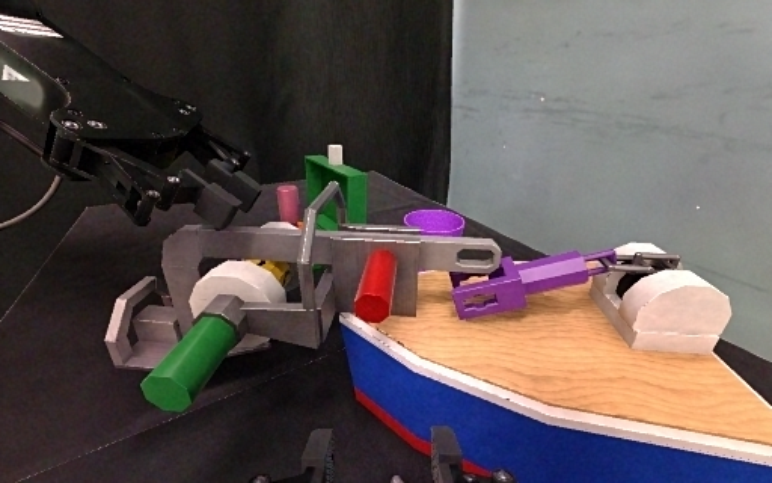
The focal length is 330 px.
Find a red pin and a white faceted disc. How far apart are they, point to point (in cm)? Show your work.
Red pin: at (373, 293), depth ≈ 14.7 cm
White faceted disc: at (257, 283), depth ≈ 17.6 cm
Offset in the image plane ≈ 6.2 cm
Depth offset = 17.6 − 14.7 = 2.9 cm
Total distance = √(offset in the image plane² + depth offset²) = √(6.2² + 2.9²) = 6.8 cm
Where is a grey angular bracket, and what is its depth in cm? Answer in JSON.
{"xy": [159, 343], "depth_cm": 24.0}
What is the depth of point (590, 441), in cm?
15.0
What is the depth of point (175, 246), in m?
0.209
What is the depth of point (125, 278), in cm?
40.0
